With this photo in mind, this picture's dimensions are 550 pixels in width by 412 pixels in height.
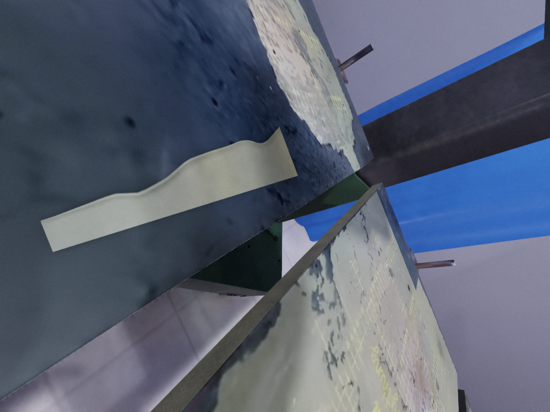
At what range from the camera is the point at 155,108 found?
14.7cm

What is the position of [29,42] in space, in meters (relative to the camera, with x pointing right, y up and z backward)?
(-0.110, 0.073, -0.105)

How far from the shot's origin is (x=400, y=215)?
1.59m

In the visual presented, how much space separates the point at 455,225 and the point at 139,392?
188.3cm

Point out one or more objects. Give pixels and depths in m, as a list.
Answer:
- pale cream strip (239, 161): 0.191 m

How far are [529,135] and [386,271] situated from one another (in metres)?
0.38

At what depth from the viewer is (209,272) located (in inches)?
33.35

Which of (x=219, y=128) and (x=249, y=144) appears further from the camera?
(x=249, y=144)

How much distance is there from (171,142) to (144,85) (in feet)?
0.12

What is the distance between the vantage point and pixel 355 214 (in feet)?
1.15

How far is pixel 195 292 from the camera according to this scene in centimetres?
112.7

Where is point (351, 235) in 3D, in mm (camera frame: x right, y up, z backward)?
(95, -36, -320)

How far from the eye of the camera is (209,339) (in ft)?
3.67

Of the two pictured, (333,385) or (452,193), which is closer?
(333,385)

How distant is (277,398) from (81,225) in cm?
15.3

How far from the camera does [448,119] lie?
500mm

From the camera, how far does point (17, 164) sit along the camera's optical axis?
9.1 cm

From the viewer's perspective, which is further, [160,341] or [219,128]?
[160,341]
